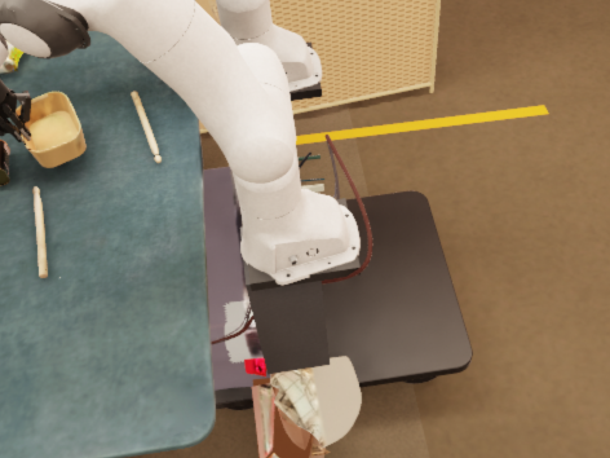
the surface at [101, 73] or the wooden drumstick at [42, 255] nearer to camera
the wooden drumstick at [42, 255]
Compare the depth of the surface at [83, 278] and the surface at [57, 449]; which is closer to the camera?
the surface at [57, 449]
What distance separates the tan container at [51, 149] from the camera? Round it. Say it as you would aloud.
one hundred fifty centimetres
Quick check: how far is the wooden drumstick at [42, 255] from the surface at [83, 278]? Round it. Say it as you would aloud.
ten centimetres
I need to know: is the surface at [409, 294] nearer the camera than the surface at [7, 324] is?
nope
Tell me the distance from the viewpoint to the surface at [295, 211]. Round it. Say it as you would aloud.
one hundred twenty-eight centimetres
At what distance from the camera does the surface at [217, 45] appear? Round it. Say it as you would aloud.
one hundred two centimetres
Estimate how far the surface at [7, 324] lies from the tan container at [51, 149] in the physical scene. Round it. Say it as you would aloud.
thirty-six centimetres
